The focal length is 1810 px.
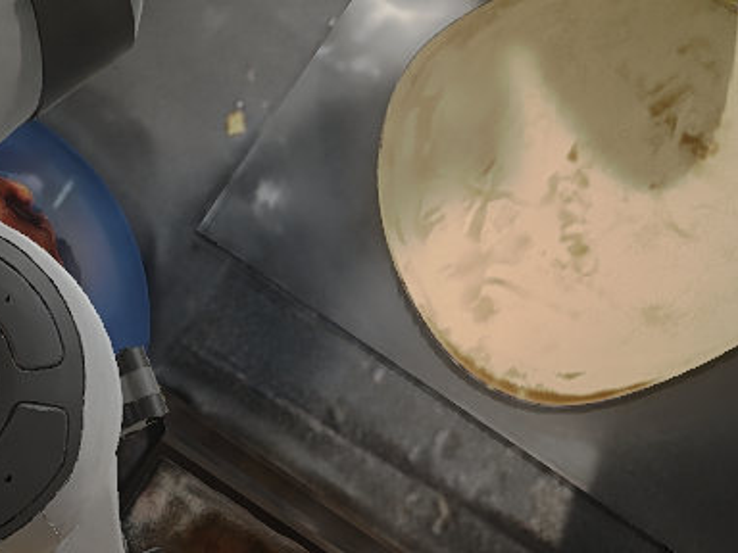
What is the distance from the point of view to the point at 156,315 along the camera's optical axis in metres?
0.932

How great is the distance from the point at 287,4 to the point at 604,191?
0.647 ft

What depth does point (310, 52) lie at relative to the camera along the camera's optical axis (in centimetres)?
96.6

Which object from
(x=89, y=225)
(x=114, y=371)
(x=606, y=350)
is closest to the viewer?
(x=114, y=371)

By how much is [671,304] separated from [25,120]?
56.9 centimetres

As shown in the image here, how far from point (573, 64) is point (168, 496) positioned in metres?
0.320

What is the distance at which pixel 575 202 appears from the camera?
38.35 inches

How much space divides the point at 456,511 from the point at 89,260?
23.0cm

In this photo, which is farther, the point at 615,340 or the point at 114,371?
the point at 615,340

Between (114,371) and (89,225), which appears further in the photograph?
(89,225)

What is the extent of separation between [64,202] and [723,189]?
0.356 m

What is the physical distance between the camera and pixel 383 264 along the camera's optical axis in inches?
37.58

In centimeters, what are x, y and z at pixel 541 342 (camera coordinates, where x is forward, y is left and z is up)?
(96.0, -9.1, -3.5)

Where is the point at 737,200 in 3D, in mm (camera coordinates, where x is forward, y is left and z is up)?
(991, -201, 41)

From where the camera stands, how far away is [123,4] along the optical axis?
0.443 m

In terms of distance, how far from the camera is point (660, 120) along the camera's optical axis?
0.990 m

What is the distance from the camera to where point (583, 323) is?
96.6 centimetres

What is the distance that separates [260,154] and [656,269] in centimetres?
22.2

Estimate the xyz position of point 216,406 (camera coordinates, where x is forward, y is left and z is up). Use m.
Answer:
(0.931, 0.078, -0.067)

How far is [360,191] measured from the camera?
95.8 centimetres

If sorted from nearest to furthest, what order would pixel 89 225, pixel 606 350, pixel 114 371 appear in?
pixel 114 371, pixel 89 225, pixel 606 350

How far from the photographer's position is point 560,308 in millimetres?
964
